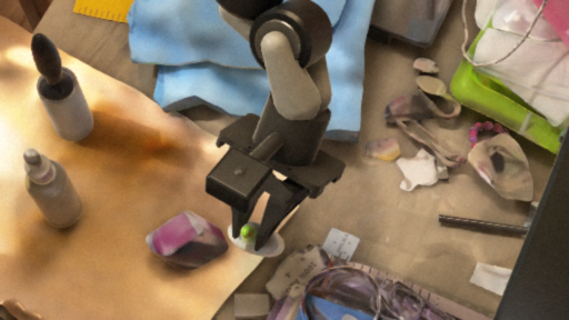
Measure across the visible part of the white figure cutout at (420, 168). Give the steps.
Real span ≈ 3.4 cm
Endpoints: (402, 171), (435, 167)
Span in pixels = √((435 − 402)² + (171 − 167)²) = 33 px
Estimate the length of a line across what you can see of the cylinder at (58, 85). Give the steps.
Real span ≈ 4.0 cm
Endpoints: (38, 95), (76, 78)
Span in pixels = √((76 − 38)² + (95 − 78)²) = 42 px
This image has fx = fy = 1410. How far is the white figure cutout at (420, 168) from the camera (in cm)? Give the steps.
Depth = focal length × real span ÷ span in pixels = 1410 × 3.4 ÷ 33 = 145.3 cm
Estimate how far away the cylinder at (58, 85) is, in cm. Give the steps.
Depth = focal length × real span ÷ span in pixels = 1410 × 4.0 ÷ 42 = 134.3 cm
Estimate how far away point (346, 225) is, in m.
1.41
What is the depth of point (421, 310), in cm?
132.6
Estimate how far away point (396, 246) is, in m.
1.40
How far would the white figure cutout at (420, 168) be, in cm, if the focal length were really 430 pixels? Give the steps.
Depth = focal length × real span ÷ span in pixels = 430 × 3.4 ÷ 33 = 44.3 cm
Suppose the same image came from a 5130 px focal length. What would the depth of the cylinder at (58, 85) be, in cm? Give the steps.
Depth = focal length × real span ÷ span in pixels = 5130 × 4.0 ÷ 42 = 488.6 cm
